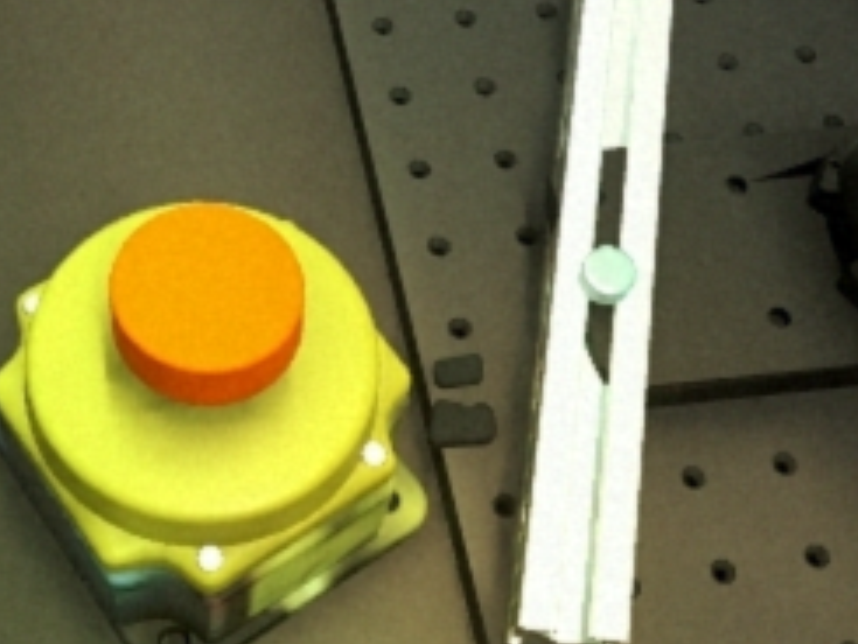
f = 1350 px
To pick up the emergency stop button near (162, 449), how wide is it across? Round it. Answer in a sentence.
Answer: A gripper closing on the emergency stop button near (162, 449) needs an opening of about 9 cm.
